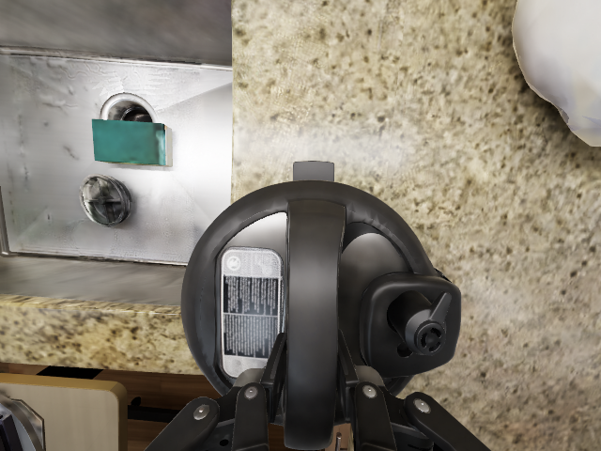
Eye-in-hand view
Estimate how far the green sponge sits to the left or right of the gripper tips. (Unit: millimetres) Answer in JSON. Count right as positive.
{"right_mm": -294}
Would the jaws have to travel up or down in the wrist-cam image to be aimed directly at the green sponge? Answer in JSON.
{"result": "up"}
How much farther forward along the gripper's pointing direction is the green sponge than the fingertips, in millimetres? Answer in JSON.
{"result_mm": 226}
